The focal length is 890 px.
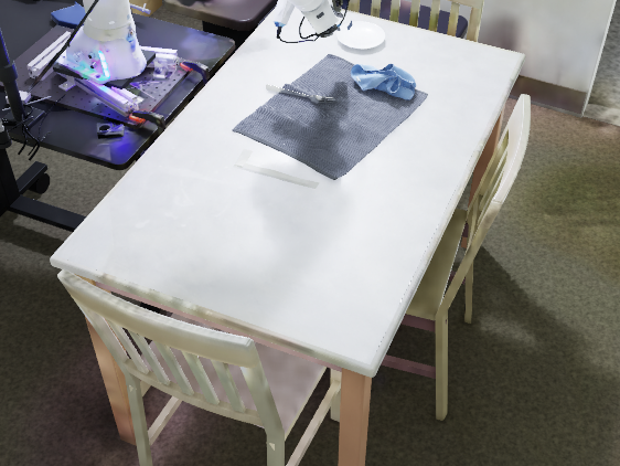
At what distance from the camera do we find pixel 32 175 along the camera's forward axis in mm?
3120

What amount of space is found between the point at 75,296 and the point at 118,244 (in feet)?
0.763

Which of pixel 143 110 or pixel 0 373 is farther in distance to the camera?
pixel 0 373

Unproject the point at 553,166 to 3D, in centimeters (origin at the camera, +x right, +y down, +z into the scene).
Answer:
(91.7, -25.2, 330.3)

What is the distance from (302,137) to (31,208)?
119.8cm

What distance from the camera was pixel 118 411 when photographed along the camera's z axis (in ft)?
7.781

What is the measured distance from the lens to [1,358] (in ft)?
8.832

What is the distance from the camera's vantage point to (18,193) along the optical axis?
3.029 meters

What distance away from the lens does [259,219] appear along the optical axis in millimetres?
2029

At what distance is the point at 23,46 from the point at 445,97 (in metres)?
1.190

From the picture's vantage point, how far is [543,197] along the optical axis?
3.183m

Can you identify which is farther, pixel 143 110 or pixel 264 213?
pixel 143 110

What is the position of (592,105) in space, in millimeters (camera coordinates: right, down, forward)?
(1153, -520, 3565)

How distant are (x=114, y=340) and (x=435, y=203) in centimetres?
78.5

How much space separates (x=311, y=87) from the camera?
2379 millimetres

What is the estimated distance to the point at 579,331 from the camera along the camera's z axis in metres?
2.744

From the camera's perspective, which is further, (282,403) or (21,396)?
(21,396)
